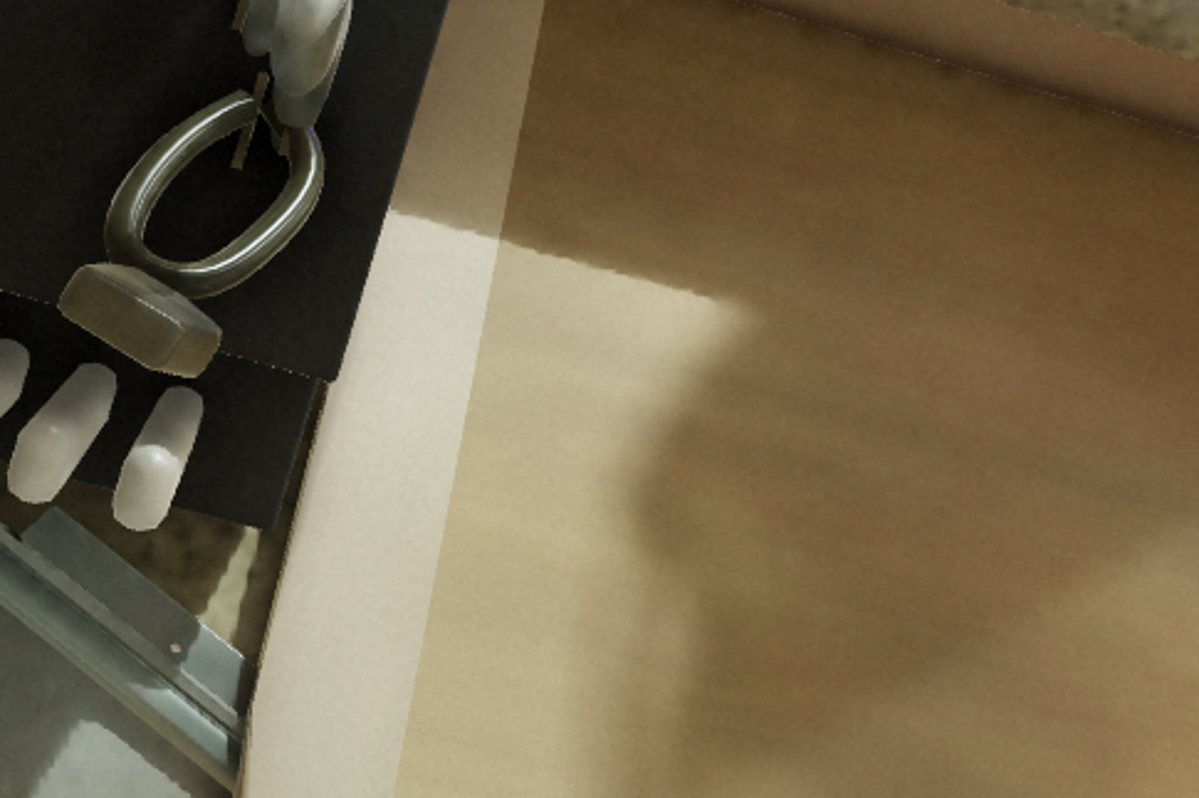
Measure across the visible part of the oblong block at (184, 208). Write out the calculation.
Actual size ≈ 3.1 cm
Edges: (131, 171), (266, 264)
Size in pixels = √((266 − 131)² + (264 − 171)²) = 164 px
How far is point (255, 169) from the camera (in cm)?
40.5
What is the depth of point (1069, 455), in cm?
59.9
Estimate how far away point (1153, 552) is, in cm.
58.6
